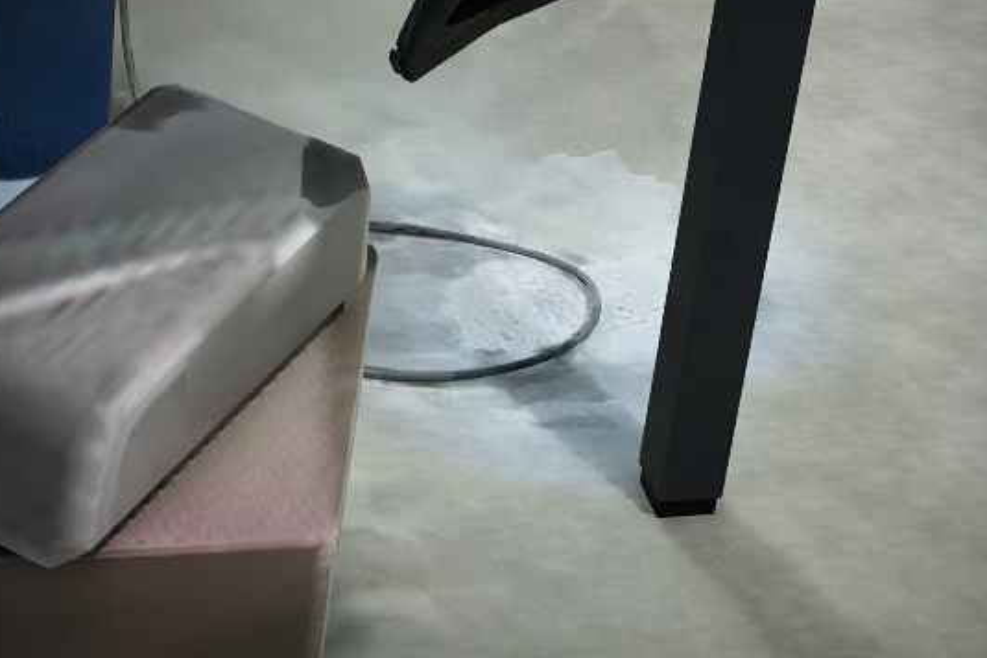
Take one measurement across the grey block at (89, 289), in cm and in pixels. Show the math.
True span ≈ 7.9 cm
Edge pixels: (6, 204), (219, 422)
Span in the image = √((219 - 6)² + (422 - 204)²) = 305 px
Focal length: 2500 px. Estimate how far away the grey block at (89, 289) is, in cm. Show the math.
Distance = focal length × true span / span in the image = 2500 × 7.9 / 305 = 64.8 cm
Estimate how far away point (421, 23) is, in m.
0.65
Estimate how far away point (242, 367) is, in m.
0.66
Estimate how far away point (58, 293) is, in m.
0.62
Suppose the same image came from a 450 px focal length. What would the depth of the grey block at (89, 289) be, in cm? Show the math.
Distance = focal length × true span / span in the image = 450 × 7.9 / 305 = 11.7 cm
